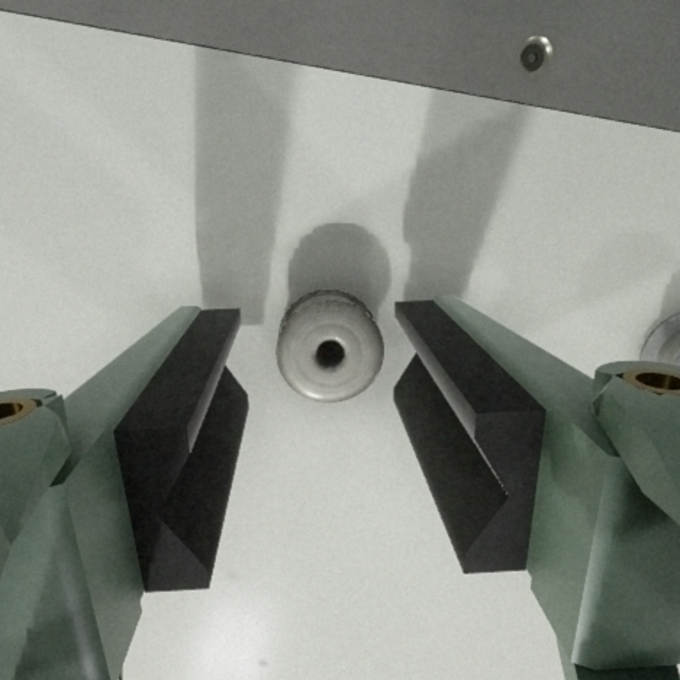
Relative to the camera, point 254,641 is deeper than point 166,351 by 7 centimeters.
The estimated depth of point 598,305 from the camera is 12 centimeters.
The distance from the camera to point 669,152 is 11 centimeters.
The distance separating point 376,167 and point 608,189 is roughly 5 centimeters.
The Euclidean distance from point 166,351 to point 254,641 measures 11 centimeters.
The segment joining point 335,106 and point 669,152 has a length of 7 centimeters.
